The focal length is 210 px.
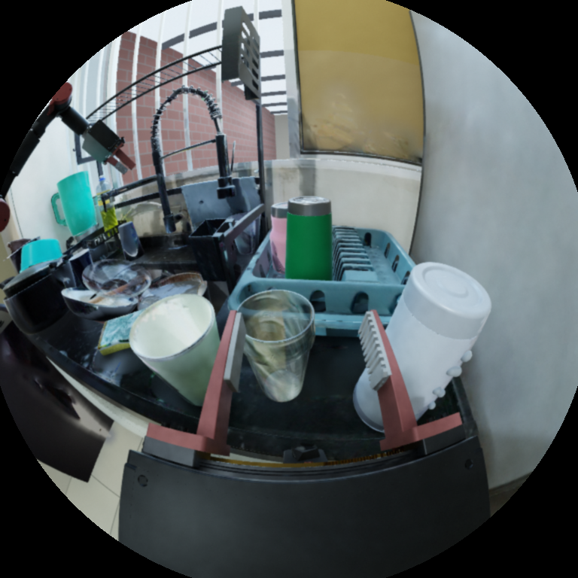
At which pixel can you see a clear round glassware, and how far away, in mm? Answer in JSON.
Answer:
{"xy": [120, 280], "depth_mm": 509}

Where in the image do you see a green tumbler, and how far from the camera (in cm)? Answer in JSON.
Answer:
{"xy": [311, 214], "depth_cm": 29.5}

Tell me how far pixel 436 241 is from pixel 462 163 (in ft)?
0.644

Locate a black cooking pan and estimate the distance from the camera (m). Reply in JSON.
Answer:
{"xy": [52, 313], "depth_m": 0.270}

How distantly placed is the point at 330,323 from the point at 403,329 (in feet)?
0.398

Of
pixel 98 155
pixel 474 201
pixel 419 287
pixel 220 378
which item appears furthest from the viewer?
pixel 98 155

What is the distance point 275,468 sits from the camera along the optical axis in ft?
0.178

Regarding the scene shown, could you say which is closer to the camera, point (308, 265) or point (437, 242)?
point (308, 265)

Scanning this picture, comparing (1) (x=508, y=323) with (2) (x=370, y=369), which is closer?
(2) (x=370, y=369)

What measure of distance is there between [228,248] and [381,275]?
0.322 m

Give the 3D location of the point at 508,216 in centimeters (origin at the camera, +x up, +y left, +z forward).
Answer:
(10.3, -31.1, 16.7)

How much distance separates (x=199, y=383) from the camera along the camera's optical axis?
0.179 m

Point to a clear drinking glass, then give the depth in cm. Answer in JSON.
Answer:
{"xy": [282, 314], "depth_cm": 21.5}

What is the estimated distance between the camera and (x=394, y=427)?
2.79 inches

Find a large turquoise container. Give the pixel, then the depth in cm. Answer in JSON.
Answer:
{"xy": [73, 202], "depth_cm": 43.0}

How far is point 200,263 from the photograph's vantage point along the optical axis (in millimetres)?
339

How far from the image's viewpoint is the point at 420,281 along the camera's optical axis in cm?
12.1

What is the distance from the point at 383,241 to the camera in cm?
52.5

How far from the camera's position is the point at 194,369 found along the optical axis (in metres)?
0.165

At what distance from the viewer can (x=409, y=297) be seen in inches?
5.01

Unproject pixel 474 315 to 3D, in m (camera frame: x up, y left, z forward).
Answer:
(-0.016, -0.112, 0.091)

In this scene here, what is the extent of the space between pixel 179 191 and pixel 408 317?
647 millimetres
